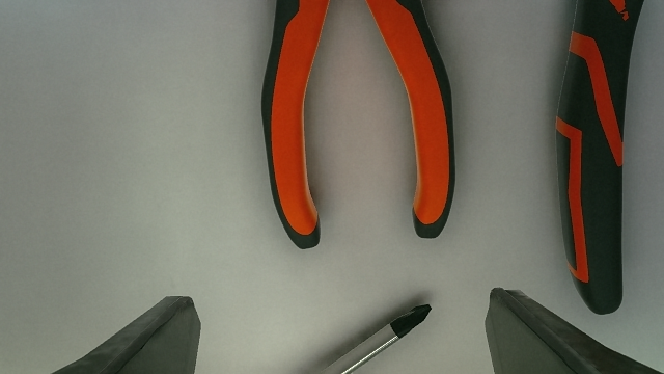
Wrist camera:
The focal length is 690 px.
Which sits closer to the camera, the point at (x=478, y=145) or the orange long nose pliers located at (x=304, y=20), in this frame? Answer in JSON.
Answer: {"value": "orange long nose pliers located at (x=304, y=20)"}
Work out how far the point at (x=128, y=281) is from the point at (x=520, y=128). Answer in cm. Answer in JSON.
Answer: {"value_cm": 13.8}
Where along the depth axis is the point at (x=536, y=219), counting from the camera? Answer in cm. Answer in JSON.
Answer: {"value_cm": 22.5}
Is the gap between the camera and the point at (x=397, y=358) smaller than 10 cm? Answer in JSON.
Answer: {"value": false}
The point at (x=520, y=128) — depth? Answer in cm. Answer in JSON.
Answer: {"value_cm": 21.5}
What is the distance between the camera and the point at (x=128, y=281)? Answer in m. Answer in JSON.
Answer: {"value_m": 0.234}
